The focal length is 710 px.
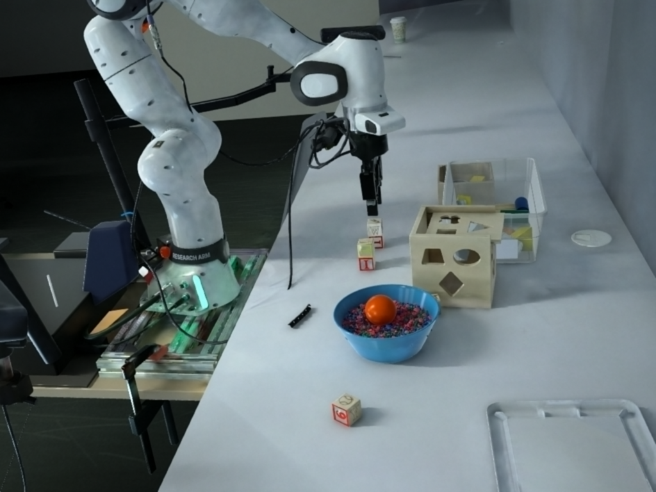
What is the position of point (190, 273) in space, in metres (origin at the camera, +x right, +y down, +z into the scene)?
(-0.291, 0.058, 1.514)

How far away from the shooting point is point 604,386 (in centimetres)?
104.7

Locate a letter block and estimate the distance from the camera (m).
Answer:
[349,404], 1.026 m

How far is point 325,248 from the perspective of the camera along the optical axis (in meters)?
1.576

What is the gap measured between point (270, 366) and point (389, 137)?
1244 millimetres

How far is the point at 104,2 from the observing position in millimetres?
1256

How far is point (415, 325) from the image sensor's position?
1173 mm

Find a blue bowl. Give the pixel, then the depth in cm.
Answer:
(368, 346), 113.1 cm

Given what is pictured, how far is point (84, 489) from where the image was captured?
2.496 metres

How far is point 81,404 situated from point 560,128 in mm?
2149

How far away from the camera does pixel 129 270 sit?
1519mm

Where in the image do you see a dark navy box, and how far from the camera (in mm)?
(105, 253), 1508 mm

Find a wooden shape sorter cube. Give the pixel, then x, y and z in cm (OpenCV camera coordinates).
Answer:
[426,255], at (19.0, 1.9, 138.2)

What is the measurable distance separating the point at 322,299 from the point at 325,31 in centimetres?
85.2

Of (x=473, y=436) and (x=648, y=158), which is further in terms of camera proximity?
(x=648, y=158)

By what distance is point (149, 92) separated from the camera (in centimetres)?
137.4

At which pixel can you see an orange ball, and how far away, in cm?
(379, 307), 117.3 cm

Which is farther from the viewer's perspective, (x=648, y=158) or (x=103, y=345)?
(x=103, y=345)

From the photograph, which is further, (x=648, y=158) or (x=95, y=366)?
(x=95, y=366)

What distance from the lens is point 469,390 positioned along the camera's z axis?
3.523 feet

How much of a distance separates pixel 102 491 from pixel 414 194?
155.6 cm

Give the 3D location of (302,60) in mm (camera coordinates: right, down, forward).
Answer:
(-48, -348, 1341)
